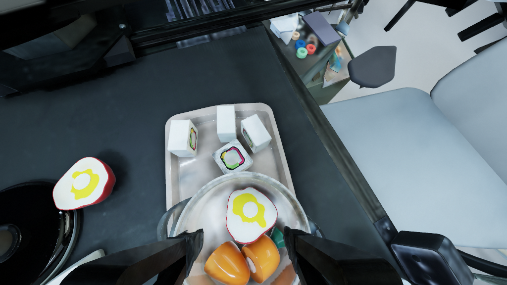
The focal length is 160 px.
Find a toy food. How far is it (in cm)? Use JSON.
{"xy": [91, 185], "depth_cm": 16.6}
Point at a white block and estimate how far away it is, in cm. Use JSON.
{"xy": [241, 162], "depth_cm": 18.6}
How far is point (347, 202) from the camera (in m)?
0.204
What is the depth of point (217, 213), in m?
0.185
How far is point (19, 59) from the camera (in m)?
0.199
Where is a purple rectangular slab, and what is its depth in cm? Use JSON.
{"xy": [318, 27], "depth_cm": 60.1}
